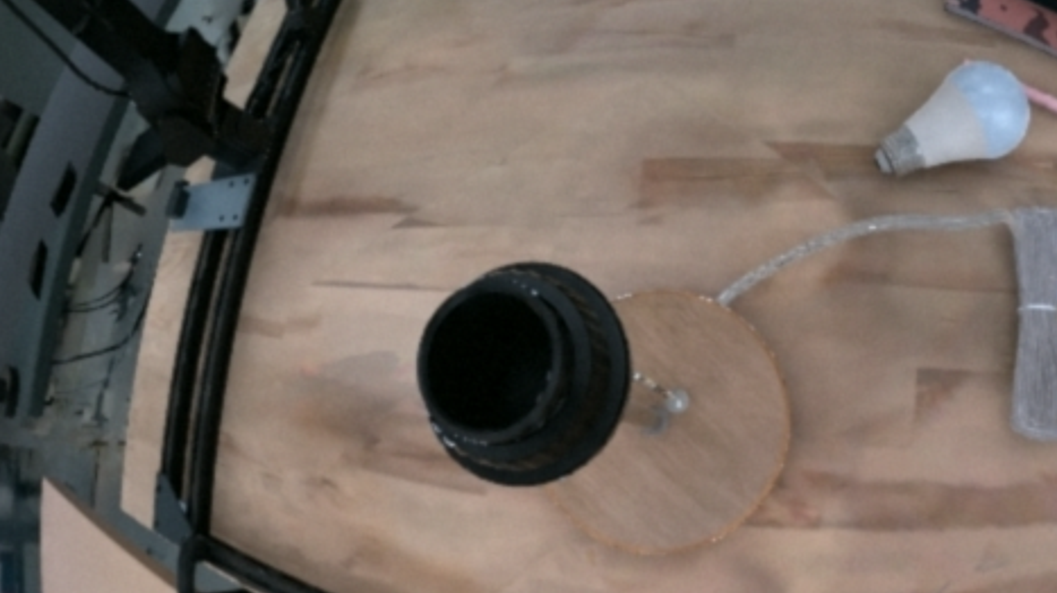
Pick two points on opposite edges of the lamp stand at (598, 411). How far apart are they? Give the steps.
Real size ≈ 12.4 cm
Edge pixels: (575, 522), (624, 296)
Apparent size = √((624 − 575)² + (522 − 296)²) = 231 px
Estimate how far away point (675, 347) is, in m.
0.295
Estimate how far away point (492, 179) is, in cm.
39.9
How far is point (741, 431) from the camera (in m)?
0.274
